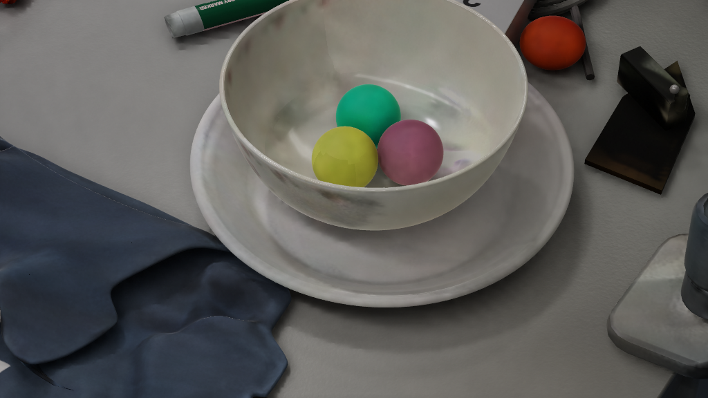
Please tell me the depth of pixel (177, 12) as seen from the camera. Give it in mm.
Answer:
Somewhere near 1245 millimeters.
camera to the pink ball at (406, 147) distance pls
Give it in mm.
Answer:
About 1116 millimeters.
How far is it from the yellow ball at (354, 164) over to the pink ball at (406, 147)? Give it in mm.
Answer:
About 32 millimeters apart.
Find the distance between the yellow ball at (354, 164) and the camera. Give it in mm.
Answer:
Maybe 1112 millimeters.
